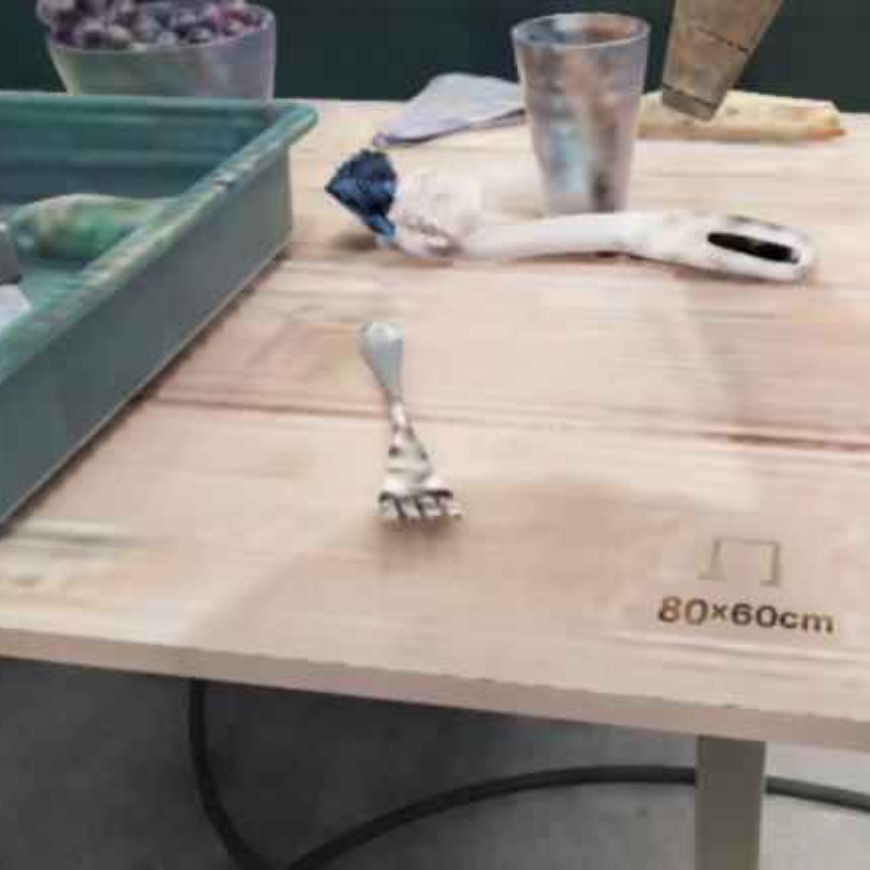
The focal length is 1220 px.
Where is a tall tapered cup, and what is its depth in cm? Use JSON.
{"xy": [562, 77], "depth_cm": 62.5}
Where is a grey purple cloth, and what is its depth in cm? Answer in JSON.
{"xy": [419, 119], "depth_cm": 84.1}
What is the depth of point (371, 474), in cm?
47.4
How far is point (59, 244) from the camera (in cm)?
63.1
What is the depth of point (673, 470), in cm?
47.0
